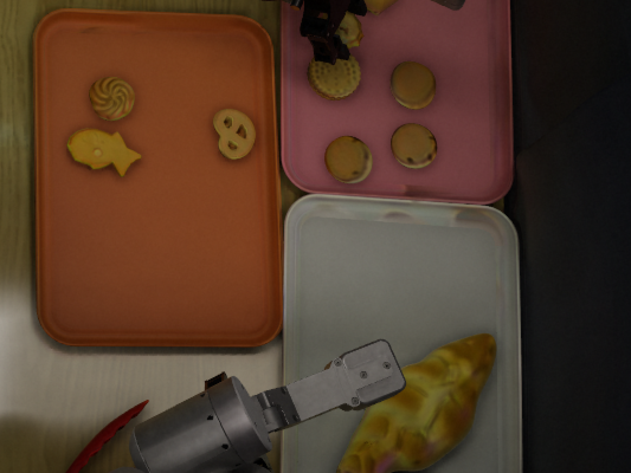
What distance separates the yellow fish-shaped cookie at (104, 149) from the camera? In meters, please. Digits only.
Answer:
1.90
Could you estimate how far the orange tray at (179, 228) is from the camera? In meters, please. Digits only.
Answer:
1.91
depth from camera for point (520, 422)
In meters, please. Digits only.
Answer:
1.93
